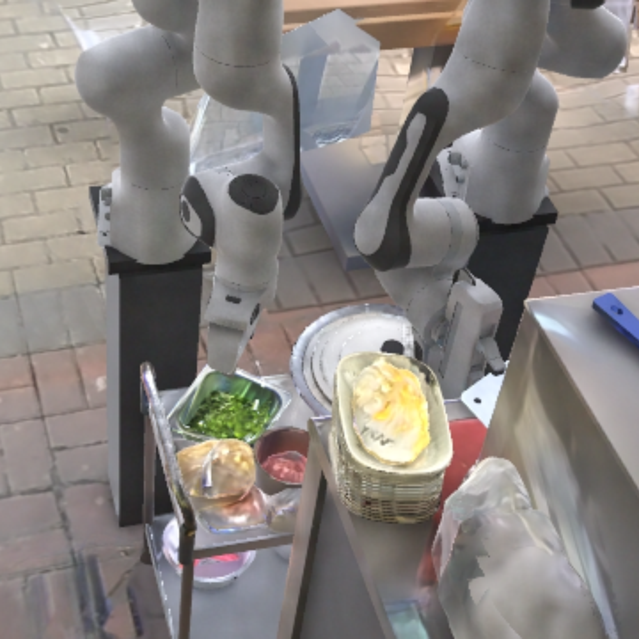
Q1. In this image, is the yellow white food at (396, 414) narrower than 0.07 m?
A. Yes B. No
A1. B.

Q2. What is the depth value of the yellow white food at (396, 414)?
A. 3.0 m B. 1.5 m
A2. B.

